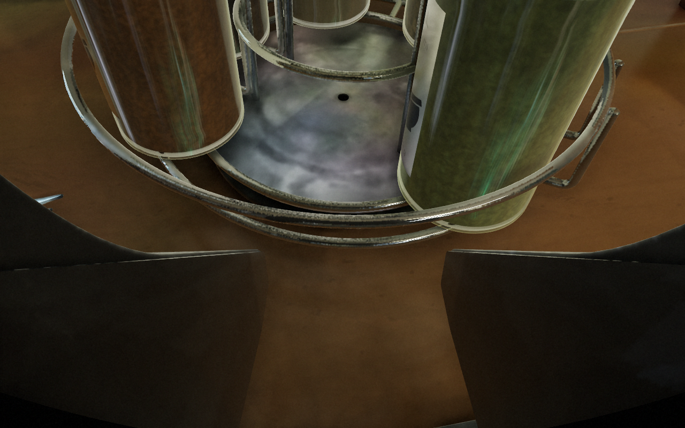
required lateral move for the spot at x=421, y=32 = Right
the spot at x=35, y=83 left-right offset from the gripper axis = 0.14 meters left
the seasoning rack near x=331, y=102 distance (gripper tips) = 0.09 meters
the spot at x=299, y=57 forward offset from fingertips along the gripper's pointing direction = 0.12 meters
